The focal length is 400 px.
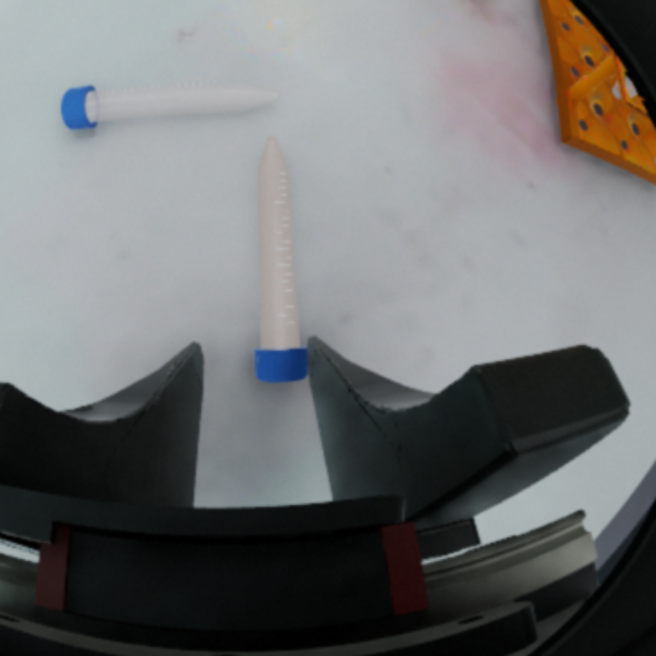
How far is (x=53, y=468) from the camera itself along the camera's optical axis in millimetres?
40

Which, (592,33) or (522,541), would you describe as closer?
(522,541)

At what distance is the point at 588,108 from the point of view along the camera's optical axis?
0.174 m

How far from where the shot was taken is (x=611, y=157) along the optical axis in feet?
0.593

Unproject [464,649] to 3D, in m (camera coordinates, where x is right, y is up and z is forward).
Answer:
(0.011, -0.025, 0.022)

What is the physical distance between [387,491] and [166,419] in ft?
0.186

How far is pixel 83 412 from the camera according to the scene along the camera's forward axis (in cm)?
6.8

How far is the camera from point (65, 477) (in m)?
0.043

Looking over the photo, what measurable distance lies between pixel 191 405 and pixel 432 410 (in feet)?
0.307

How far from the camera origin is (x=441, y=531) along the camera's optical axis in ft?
0.245

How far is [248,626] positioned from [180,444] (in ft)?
0.296

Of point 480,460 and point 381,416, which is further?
point 381,416

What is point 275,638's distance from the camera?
2.7 centimetres

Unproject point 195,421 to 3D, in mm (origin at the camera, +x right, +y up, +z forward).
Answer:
(-43, -32, 127)

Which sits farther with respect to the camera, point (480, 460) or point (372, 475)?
point (372, 475)

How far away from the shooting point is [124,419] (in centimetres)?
6.7
